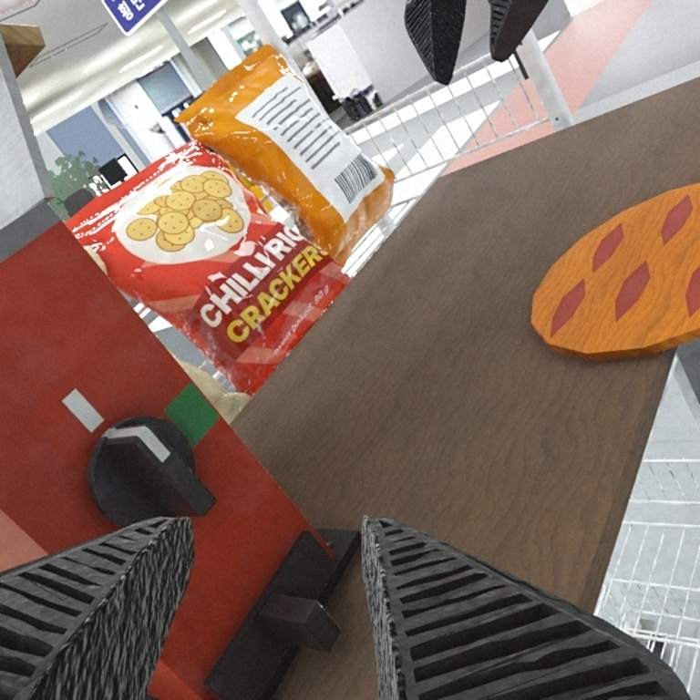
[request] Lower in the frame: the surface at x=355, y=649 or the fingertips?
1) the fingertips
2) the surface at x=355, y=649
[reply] 2) the surface at x=355, y=649
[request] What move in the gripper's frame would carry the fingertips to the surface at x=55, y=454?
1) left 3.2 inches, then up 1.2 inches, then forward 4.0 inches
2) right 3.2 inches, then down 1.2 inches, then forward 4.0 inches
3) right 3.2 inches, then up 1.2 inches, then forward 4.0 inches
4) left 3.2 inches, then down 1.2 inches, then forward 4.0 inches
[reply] 4) left 3.2 inches, then down 1.2 inches, then forward 4.0 inches
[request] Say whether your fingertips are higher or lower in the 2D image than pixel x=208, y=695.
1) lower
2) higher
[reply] 2) higher
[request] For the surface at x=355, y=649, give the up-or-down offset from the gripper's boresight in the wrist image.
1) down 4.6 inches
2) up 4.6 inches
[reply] 1) down 4.6 inches
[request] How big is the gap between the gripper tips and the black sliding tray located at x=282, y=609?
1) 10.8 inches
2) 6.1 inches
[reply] 2) 6.1 inches
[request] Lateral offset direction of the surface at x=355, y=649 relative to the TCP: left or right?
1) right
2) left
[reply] 1) right
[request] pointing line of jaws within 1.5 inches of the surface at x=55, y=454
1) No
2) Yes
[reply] 1) No
